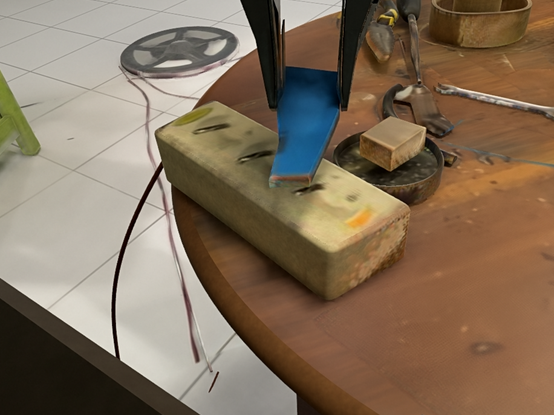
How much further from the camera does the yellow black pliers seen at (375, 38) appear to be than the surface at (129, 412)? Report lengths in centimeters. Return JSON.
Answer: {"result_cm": 30.0}
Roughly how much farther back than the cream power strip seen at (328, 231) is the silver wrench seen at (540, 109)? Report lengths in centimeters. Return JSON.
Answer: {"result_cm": 13.4}
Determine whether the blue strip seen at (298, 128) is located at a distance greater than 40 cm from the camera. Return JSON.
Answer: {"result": false}
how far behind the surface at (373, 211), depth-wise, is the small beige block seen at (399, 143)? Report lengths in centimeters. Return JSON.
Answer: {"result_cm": 5.1}
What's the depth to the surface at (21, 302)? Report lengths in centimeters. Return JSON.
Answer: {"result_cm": 21.3}
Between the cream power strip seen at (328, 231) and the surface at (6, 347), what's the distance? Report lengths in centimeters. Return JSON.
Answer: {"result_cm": 14.0}
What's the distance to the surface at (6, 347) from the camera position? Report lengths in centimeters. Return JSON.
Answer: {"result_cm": 18.9}
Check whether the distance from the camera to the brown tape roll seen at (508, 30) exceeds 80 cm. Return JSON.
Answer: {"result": false}
